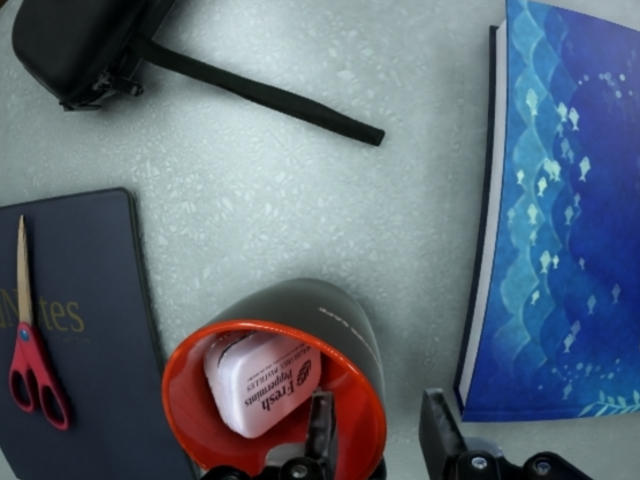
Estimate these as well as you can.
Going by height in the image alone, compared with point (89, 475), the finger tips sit higher.
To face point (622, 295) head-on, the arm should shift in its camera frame up.
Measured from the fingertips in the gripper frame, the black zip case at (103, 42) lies 0.13 metres left, 0.16 metres up and 0.04 metres forward.
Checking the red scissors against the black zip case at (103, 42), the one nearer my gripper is the black zip case.
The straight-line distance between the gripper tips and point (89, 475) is 0.31 metres.
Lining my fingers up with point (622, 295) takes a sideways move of 0.13 metres right.
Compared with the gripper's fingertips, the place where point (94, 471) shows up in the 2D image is lower.
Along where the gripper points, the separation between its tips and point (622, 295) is 0.02 metres.
